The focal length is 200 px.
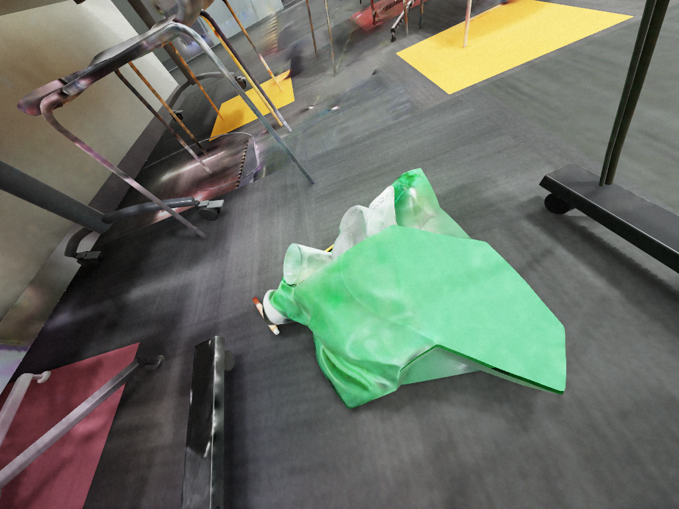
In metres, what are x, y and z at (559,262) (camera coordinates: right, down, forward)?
(0.429, 0.016, 0.393)

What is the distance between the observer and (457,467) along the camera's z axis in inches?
11.89

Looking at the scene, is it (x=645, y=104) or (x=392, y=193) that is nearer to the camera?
(x=392, y=193)

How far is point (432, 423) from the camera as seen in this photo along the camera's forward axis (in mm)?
333

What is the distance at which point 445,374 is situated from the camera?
1.173ft

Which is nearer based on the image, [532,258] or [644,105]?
[532,258]

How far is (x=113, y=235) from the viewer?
1.030m

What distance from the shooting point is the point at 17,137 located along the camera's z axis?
0.911 metres

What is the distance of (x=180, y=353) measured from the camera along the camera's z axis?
0.551m

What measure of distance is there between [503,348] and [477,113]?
2.501ft

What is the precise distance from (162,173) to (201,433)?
1.488 m

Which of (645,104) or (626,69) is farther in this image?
(626,69)

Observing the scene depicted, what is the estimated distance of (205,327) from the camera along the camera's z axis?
570mm

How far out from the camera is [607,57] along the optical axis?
2.036 ft

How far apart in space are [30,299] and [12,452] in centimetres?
55.6

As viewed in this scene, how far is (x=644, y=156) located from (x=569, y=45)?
1.944 ft

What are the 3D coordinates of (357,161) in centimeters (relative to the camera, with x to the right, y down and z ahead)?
(6.4, -34.1, 73.6)
